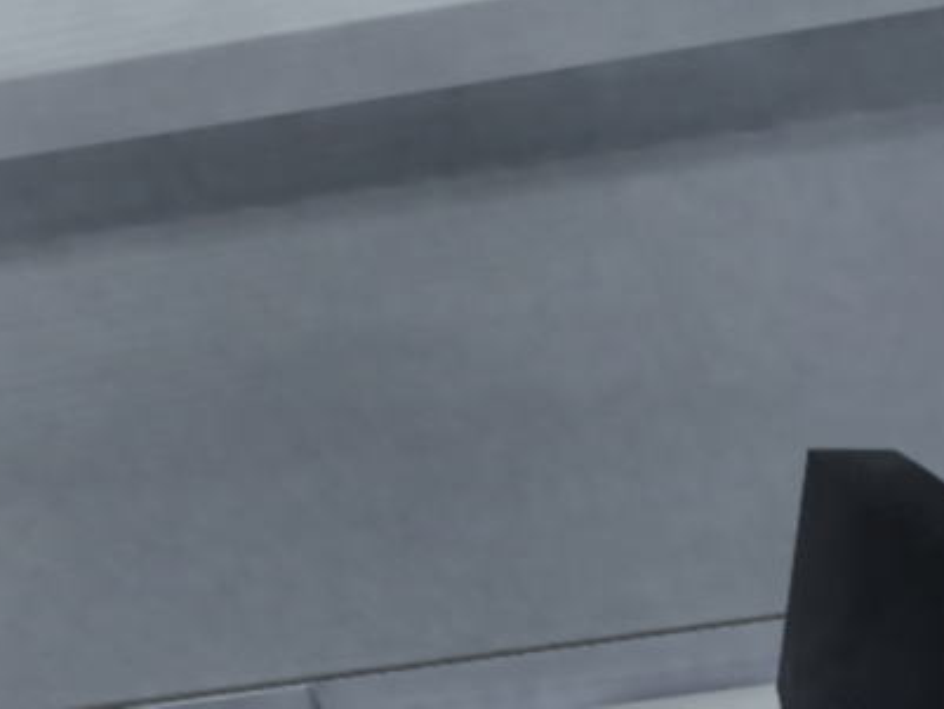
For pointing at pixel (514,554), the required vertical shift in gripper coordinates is down.
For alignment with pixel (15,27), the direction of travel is left.
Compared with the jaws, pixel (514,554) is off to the right.
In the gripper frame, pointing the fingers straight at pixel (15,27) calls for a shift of 7.5 cm left and 2.2 cm down.
